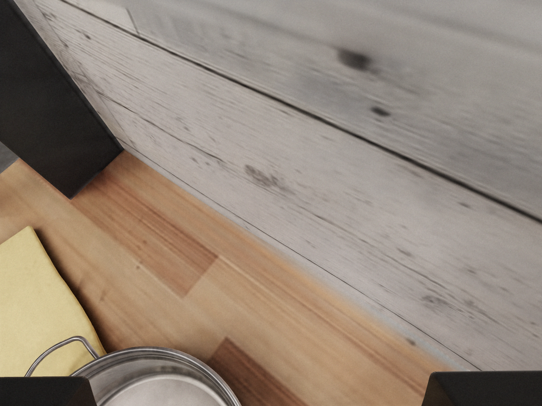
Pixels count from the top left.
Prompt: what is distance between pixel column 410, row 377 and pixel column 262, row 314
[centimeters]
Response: about 7.3 cm

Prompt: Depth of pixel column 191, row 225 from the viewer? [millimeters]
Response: about 212 mm

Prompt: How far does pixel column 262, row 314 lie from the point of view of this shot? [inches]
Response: about 7.2 in

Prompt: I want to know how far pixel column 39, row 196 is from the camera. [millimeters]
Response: about 234 mm

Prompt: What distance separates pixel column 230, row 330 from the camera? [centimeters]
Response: about 18.1 cm

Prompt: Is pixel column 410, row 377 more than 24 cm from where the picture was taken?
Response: nope

